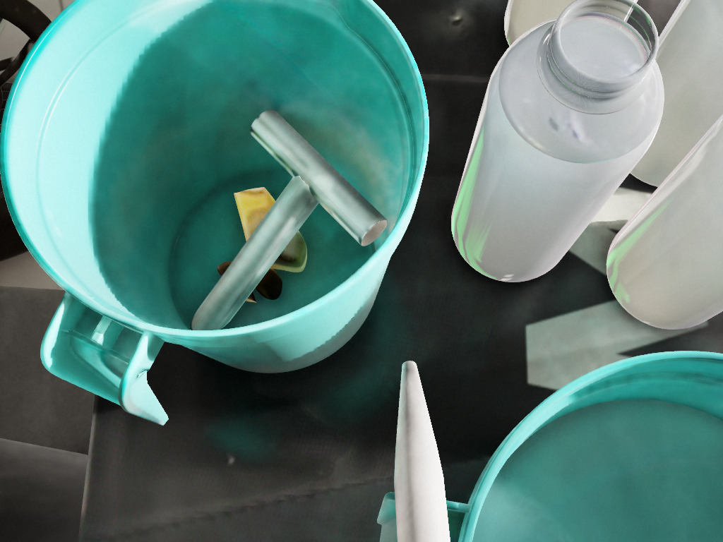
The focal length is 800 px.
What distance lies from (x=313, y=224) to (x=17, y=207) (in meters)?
0.200

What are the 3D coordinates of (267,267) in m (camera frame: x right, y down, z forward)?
(-0.049, -0.002, 0.415)

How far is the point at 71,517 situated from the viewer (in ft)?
2.159

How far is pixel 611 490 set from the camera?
0.990 ft

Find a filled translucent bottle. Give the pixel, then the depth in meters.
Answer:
[527,166], 0.306 meters

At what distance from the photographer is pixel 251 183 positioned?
1.528ft

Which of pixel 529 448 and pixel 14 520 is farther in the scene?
pixel 14 520

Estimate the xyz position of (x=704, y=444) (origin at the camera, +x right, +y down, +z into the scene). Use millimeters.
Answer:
(131, 67, 306)

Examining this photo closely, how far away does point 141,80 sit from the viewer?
355 mm

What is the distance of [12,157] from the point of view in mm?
290

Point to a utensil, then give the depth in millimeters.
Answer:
(421, 452), 197 millimeters

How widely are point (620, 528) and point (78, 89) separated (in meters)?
0.273

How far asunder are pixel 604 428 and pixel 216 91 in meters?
0.235

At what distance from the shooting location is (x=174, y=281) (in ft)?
1.474

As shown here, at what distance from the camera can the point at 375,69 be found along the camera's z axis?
0.326 metres

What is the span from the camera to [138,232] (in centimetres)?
40.7

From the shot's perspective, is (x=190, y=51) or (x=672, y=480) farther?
(x=190, y=51)

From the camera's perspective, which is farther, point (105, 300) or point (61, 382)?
point (61, 382)

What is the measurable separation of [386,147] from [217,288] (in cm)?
12.7
